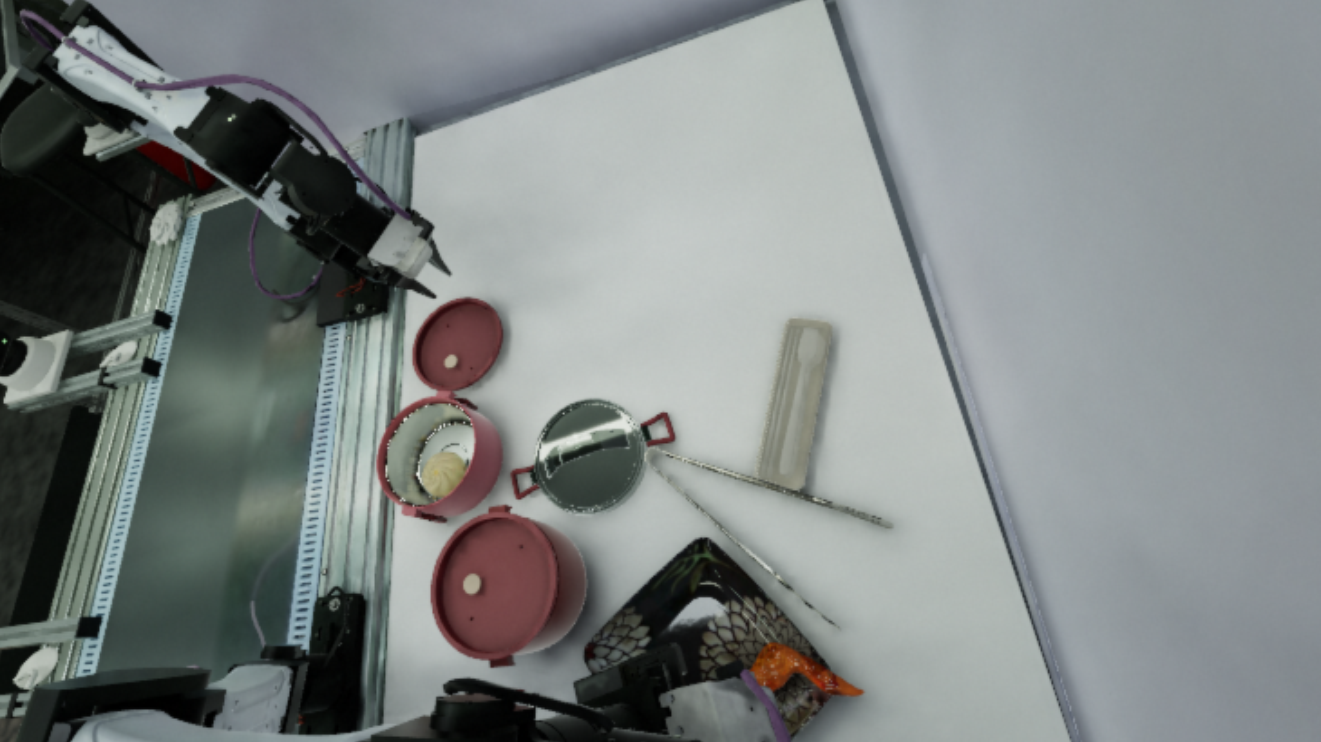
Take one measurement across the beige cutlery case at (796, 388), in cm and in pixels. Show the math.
Real size ≈ 19.9 cm
Edge pixels: (777, 484), (811, 318)
Size in the image = √((811 − 777)² + (484 − 318)²) = 169 px
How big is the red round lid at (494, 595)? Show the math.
Real size ≈ 14.6 cm
Edge pixels: (494, 512), (494, 660)
Size in the image = 660 − 512 = 148 px
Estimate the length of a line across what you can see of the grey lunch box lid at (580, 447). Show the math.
Real size ≈ 14.7 cm
Edge pixels: (546, 421), (636, 490)
Size in the image = √((636 − 546)² + (490 − 421)²) = 113 px
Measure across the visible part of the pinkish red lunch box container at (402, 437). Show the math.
Real size ≈ 15.2 cm
Edge pixels: (392, 499), (484, 417)
Size in the image = √((484 − 392)² + (499 − 417)²) = 123 px
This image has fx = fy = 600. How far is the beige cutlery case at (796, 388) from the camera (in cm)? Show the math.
Depth = focal length × real size ÷ size in the image = 600 × 19.9 ÷ 169 = 70.7 cm
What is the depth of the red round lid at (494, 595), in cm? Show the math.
Depth = focal length × real size ÷ size in the image = 600 × 14.6 ÷ 148 = 59.2 cm
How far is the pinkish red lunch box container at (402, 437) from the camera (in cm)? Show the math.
Depth = focal length × real size ÷ size in the image = 600 × 15.2 ÷ 123 = 74.1 cm
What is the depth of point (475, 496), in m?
0.755
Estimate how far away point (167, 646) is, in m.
0.846
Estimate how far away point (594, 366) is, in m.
0.793
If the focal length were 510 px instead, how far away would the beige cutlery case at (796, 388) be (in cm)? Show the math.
Depth = focal length × real size ÷ size in the image = 510 × 19.9 ÷ 169 = 60.1 cm
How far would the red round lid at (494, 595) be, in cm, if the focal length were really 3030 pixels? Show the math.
Depth = focal length × real size ÷ size in the image = 3030 × 14.6 ÷ 148 = 298.9 cm
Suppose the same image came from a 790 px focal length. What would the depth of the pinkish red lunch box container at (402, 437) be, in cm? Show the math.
Depth = focal length × real size ÷ size in the image = 790 × 15.2 ÷ 123 = 97.6 cm
